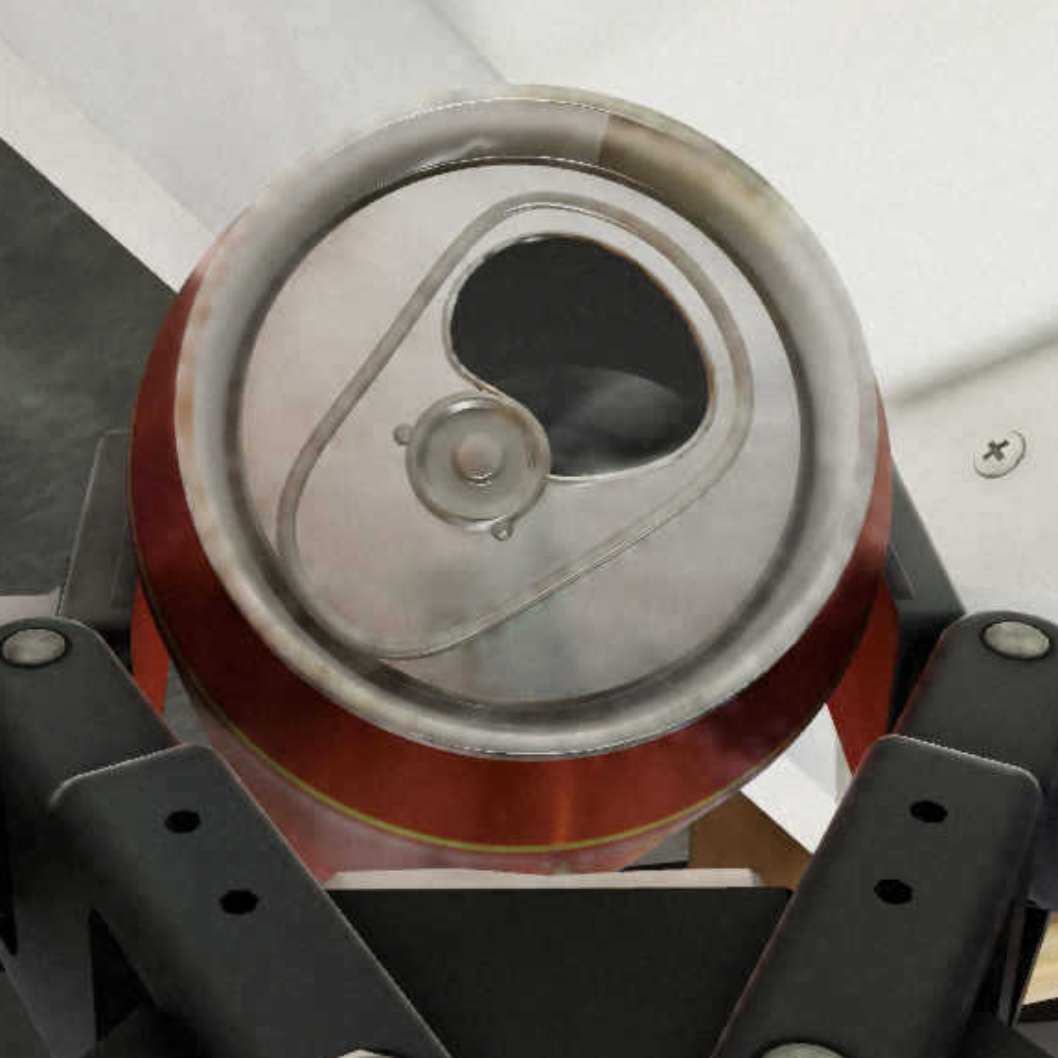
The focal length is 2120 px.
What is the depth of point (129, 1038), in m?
0.131
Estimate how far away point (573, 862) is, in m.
0.177
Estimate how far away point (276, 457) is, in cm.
16.7
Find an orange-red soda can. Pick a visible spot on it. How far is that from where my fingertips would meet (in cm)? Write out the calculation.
Where the fingertips would meet: pixel (484, 485), depth ≈ 21.7 cm
Orange-red soda can: pixel (365, 552), depth ≈ 16.4 cm
Forward = object depth - fingertip depth = 16.4 - 21.7 = -5.3 cm
Right of the fingertips ≈ -1.2 cm
Down from the fingertips ≈ 0.3 cm
Distance = √(forward² + right² + down²) = √((-5.3)² + (-1.2)² + 0.3²) = 5.4 cm
